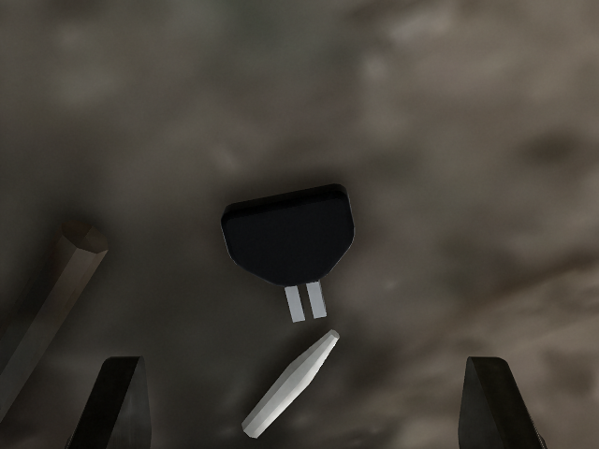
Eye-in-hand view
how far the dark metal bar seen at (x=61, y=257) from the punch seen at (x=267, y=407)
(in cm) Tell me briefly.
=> I get 8.6cm.
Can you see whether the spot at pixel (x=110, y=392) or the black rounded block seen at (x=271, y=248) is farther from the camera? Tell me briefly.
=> The black rounded block seen at (x=271, y=248), by depth.
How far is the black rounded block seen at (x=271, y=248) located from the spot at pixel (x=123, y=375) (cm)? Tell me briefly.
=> roughly 9.1cm
